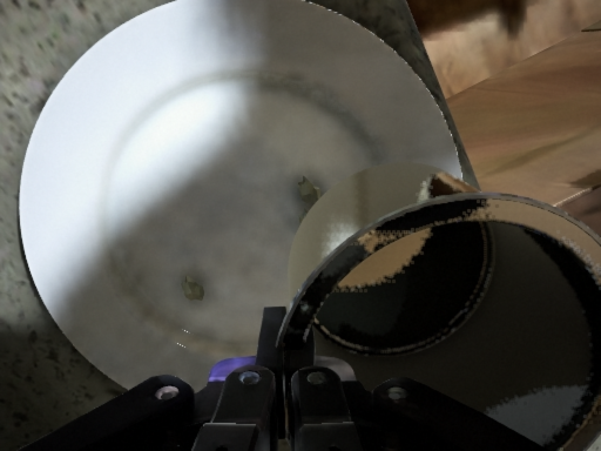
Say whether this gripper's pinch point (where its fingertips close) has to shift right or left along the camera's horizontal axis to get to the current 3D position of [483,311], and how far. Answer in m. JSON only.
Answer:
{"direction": "right", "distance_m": 0.079}

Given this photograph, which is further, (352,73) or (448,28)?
(448,28)

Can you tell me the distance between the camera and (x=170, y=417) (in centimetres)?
12.1

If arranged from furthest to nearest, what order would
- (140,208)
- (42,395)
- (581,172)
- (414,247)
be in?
(581,172) → (42,395) → (140,208) → (414,247)

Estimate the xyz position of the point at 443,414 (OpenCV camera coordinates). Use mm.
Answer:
(30, 40, 119)

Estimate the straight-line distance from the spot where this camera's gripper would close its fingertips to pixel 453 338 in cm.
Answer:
8.9

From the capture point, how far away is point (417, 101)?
270 mm

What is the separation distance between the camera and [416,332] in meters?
0.241

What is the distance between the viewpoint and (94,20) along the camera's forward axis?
26.7cm

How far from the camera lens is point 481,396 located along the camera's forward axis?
200mm

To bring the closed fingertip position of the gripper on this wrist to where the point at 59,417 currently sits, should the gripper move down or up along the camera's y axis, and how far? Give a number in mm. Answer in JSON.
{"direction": "down", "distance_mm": 77}

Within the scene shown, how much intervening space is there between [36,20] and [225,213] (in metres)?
0.128

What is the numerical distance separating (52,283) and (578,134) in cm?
55.1

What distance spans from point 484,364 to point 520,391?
2.3cm

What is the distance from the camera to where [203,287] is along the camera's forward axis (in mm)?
304

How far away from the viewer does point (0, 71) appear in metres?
0.270

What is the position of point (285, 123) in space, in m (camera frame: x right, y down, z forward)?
(-0.007, -0.051, 0.283)

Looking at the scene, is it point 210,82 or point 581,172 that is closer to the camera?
point 210,82

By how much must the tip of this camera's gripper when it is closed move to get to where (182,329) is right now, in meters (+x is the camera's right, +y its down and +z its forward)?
(-0.061, 0.023, 0.131)

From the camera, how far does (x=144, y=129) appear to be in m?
0.277

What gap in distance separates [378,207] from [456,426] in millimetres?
71

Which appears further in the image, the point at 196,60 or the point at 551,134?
the point at 551,134

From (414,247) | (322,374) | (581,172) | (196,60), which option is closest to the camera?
(322,374)

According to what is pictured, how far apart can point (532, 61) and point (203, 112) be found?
0.881 meters

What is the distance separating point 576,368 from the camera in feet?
0.556

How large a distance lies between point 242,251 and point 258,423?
18.9cm

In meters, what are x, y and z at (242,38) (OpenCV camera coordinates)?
(-0.027, -0.087, 0.259)
